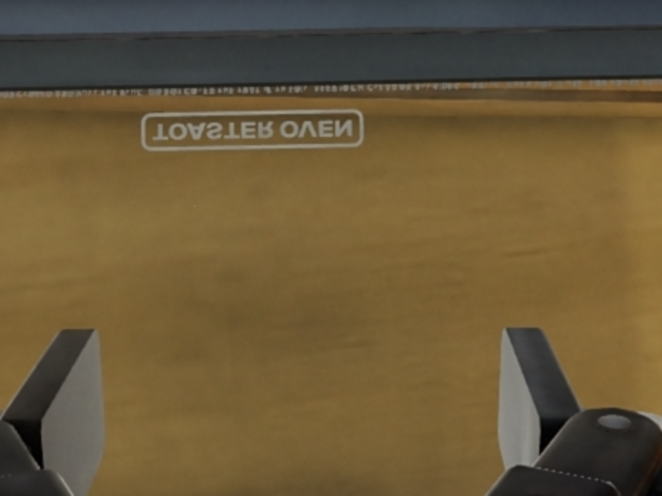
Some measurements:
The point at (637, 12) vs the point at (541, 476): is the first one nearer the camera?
No.
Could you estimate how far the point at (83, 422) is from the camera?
167 millimeters.
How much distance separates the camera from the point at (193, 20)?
304 millimeters.
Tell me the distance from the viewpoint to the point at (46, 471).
116 millimeters.
